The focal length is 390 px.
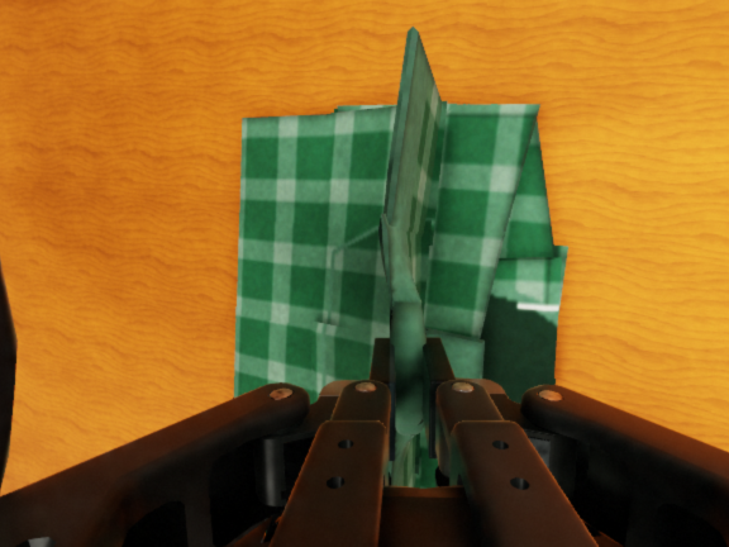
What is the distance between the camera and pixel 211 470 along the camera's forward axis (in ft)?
0.263

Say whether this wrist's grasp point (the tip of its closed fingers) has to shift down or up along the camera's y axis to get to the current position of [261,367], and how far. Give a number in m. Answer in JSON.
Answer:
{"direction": "down", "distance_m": 0.031}

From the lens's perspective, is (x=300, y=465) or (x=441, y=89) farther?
(x=441, y=89)

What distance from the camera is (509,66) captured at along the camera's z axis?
0.667 feet

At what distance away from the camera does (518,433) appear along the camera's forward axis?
62mm

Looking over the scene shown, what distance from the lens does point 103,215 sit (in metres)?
0.333

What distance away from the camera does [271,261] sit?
0.860 ft

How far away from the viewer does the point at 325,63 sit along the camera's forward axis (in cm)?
24.5

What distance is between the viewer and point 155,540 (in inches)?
2.91

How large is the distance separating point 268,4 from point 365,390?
270 millimetres

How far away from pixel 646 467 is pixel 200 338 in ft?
0.973

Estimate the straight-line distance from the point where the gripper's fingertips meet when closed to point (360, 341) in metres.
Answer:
0.093

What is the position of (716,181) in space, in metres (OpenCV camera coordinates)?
(0.168, -0.044, 0.171)

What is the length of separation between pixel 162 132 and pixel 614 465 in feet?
1.097

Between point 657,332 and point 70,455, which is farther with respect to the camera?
point 70,455

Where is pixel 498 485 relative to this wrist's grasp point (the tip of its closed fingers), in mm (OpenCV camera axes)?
(2, -5, -85)

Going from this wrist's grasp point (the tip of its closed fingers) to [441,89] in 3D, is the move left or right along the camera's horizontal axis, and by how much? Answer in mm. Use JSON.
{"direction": "right", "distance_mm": 29}

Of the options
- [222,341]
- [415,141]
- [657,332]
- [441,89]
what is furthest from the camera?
[222,341]

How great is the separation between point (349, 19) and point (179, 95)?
0.456ft

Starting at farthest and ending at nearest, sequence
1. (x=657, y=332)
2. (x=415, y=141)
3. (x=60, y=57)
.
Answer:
(x=60, y=57), (x=657, y=332), (x=415, y=141)

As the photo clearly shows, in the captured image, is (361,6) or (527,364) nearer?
(527,364)

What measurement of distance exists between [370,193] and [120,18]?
25.1cm

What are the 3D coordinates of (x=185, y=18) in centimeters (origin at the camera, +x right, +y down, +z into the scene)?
(-12.5, -17.9, 28.4)

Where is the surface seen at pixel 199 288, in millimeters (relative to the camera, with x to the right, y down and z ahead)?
(-122, 11, 300)

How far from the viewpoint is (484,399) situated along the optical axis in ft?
0.271

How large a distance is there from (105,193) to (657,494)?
384 millimetres

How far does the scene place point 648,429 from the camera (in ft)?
0.221
